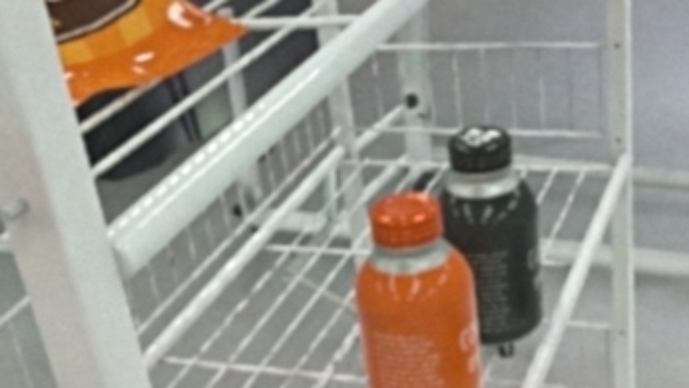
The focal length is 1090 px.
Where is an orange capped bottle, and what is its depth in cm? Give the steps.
Position in the image: (395, 311)
Endpoints: (358, 318), (475, 308)
Size in pixels = √((475 - 358)² + (318 - 308)²) = 117 px
True size ≈ 6.3 cm
Distance = focal length × true size / size in pixels = 1090 × 6.3 / 117 = 58.7 cm
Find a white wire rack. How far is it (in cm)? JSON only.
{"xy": [14, 126], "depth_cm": 21.1}
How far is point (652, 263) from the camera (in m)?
1.821
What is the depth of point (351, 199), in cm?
100.9
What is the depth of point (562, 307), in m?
0.693
